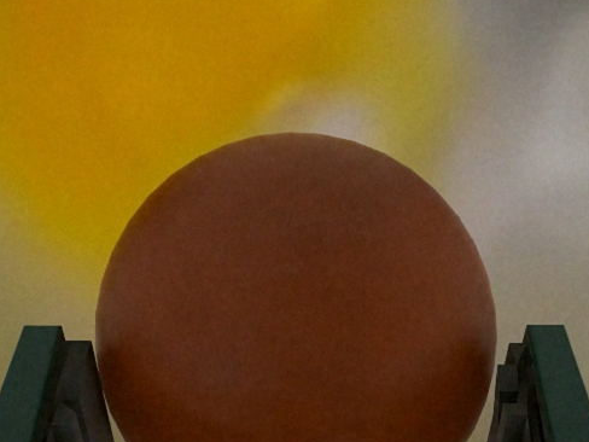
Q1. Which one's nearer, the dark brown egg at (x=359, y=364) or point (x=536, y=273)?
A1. Pretty sure it's the dark brown egg at (x=359, y=364).

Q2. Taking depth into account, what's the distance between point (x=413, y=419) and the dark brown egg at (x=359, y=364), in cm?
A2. The distance is about 0.9 cm.

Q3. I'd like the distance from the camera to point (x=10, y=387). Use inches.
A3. 3.8 in from the camera.

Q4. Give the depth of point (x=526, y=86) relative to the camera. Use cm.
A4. 16.1 cm from the camera.

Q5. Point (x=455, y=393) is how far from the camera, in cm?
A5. Roughly 10.1 cm from the viewpoint.

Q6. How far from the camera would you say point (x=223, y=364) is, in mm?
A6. 94 mm from the camera.

